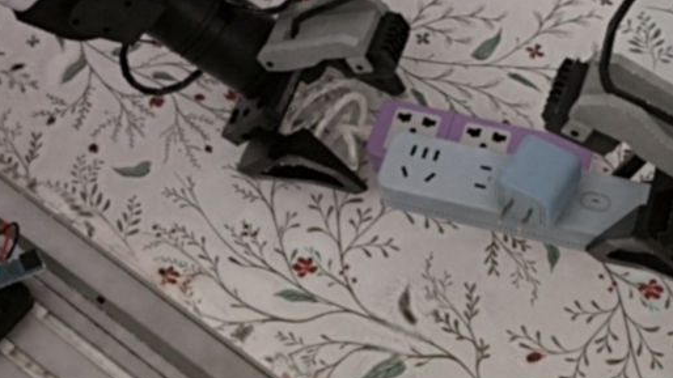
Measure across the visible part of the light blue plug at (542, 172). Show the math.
True size ≈ 4.8 cm
Edges: (516, 214), (559, 146)
Size in the image = sqrt((559 - 516)^2 + (214 - 146)^2) = 80 px
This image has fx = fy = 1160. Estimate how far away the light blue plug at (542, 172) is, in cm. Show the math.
Distance = focal length * true size / size in the image = 1160 * 4.8 / 80 = 69.6 cm
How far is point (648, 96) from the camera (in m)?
0.614
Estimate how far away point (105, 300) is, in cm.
80.7
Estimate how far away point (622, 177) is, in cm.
70.3
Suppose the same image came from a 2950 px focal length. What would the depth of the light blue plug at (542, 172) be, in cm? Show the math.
Distance = focal length * true size / size in the image = 2950 * 4.8 / 80 = 177.0 cm
